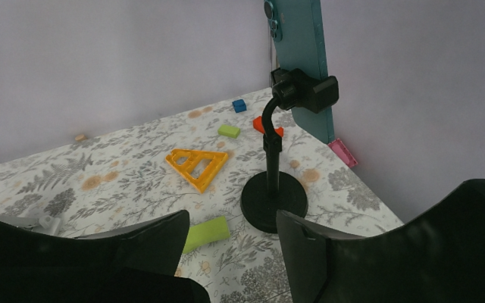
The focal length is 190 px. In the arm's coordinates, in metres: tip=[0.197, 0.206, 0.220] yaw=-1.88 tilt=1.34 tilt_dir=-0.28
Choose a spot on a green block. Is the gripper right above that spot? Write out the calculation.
Green block: pixel (217, 228)
Spot straight below the gripper: (253, 270)
Error right in the picture ≈ -0.049 m
Error up in the picture ≈ 0.052 m
Picture right, in the arm's axes = (cos(yaw), sin(yaw)) = (cos(-1.88), sin(-1.88)) = (-0.304, -0.953)
Picture up, in the arm's axes = (-sin(yaw), cos(yaw)) = (0.953, -0.304)
Move = error right × picture right + error up × picture up = -0.049 × (-0.304, -0.953) + 0.052 × (0.953, -0.304) = (0.064, 0.031) m
Goal = tip + move = (0.197, 0.206) + (0.064, 0.031) = (0.261, 0.237) m
Length of the move = √(0.064² + 0.031²) = 0.071 m
Lined up (within 0.02 m)? 0.071 ≥ 0.02, so no
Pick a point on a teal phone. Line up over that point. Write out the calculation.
Teal phone: pixel (302, 16)
Spot straight below the gripper: (253, 270)
Error right in the picture ≈ 0.061 m
Error up in the picture ≈ 0.107 m
Picture right, in the arm's axes = (cos(yaw), sin(yaw)) = (cos(-1.88), sin(-1.88)) = (-0.304, -0.953)
Picture up, in the arm's axes = (-sin(yaw), cos(yaw)) = (0.953, -0.304)
Move = error right × picture right + error up × picture up = 0.061 × (-0.304, -0.953) + 0.107 × (0.953, -0.304) = (0.083, -0.091) m
Goal = tip + move = (0.197, 0.206) + (0.083, -0.091) = (0.280, 0.115) m
Length of the move = √(0.083² + (-0.091)²) = 0.123 m
Lined up before the move (within 0.02 m)? 0.123 ≥ 0.02, so no
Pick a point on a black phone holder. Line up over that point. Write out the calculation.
Black phone holder: pixel (266, 189)
Spot straight below the gripper: (253, 270)
Error right in the picture ≈ 0.028 m
Error up in the picture ≈ 0.115 m
Picture right, in the arm's axes = (cos(yaw), sin(yaw)) = (cos(-1.88), sin(-1.88)) = (-0.304, -0.953)
Picture up, in the arm's axes = (-sin(yaw), cos(yaw)) = (0.953, -0.304)
Move = error right × picture right + error up × picture up = 0.028 × (-0.304, -0.953) + 0.115 × (0.953, -0.304) = (0.101, -0.062) m
Goal = tip + move = (0.197, 0.206) + (0.101, -0.062) = (0.298, 0.144) m
Length of the move = √(0.101² + (-0.062)²) = 0.119 m
Lined up before the move (within 0.02 m)? 0.119 ≥ 0.02, so no
